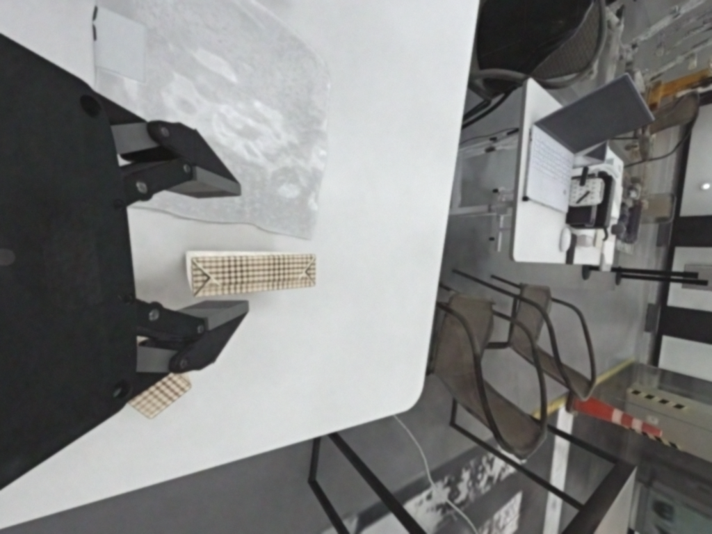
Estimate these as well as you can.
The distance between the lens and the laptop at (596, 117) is 88.4 cm.
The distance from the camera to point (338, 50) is 36.7 cm.
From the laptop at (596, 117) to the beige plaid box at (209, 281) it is 122.3 cm.
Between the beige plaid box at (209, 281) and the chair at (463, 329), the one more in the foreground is the beige plaid box.
